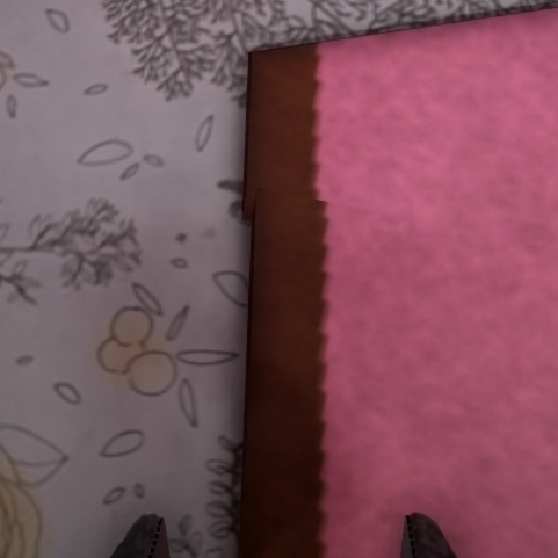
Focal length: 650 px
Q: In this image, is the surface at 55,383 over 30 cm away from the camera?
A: No
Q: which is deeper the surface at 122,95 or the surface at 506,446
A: The surface at 122,95
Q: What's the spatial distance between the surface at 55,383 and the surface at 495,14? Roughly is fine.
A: Approximately 11 cm
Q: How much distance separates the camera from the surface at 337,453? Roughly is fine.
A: Approximately 12 cm
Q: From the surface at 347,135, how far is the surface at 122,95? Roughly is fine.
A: Approximately 5 cm
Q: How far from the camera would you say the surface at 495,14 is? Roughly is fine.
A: Approximately 12 cm
